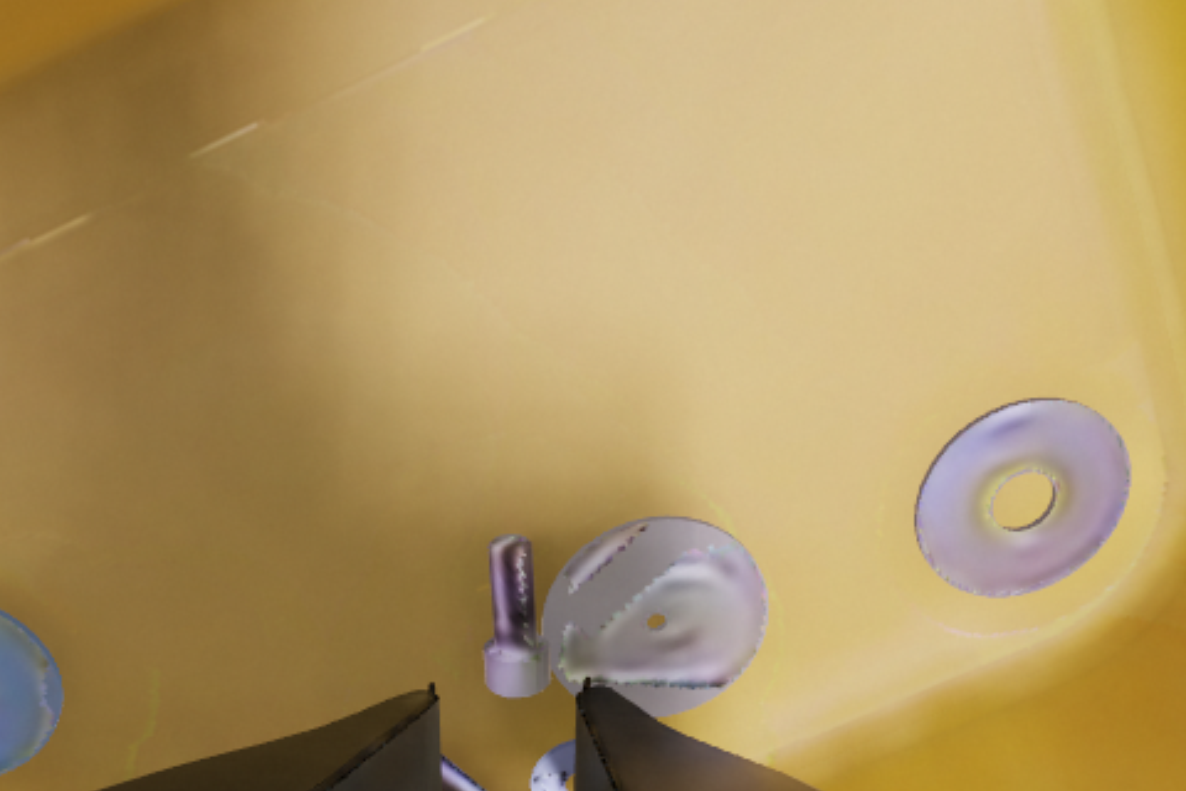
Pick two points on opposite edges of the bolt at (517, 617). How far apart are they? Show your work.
Real span ≈ 2.3 cm
Edges: (517, 533), (517, 696)
Apparent span = 696 - 533 = 163 px
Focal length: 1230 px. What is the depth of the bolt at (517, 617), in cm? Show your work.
Depth = focal length * real span / apparent span = 1230 * 2.3 / 163 = 17.4 cm
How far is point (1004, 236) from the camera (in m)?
0.163
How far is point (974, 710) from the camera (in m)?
0.190
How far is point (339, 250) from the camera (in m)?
0.154
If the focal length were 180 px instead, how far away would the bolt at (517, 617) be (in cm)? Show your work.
Depth = focal length * real span / apparent span = 180 * 2.3 / 163 = 2.5 cm
